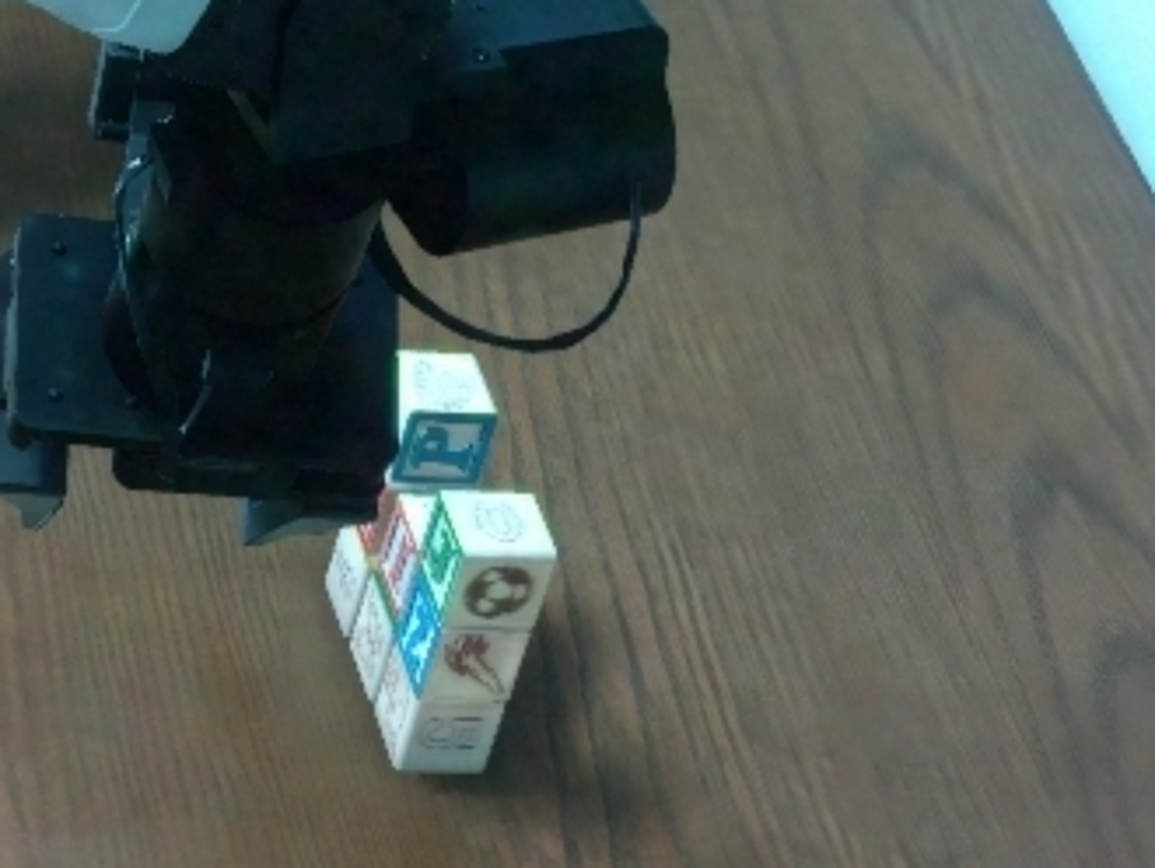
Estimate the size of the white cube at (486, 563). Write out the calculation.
Real size ≈ 4.0 cm
Edges: (486, 494), (486, 626)
Size in the image = 626 − 494 = 132 px
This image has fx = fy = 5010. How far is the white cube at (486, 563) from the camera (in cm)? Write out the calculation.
Depth = focal length × real size ÷ size in the image = 5010 × 4.0 ÷ 132 = 151.8 cm
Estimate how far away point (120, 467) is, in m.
1.304
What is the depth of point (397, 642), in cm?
154.7
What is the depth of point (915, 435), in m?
1.762
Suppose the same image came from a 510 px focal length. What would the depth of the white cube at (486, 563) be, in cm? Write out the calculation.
Depth = focal length × real size ÷ size in the image = 510 × 4.0 ÷ 132 = 15.5 cm
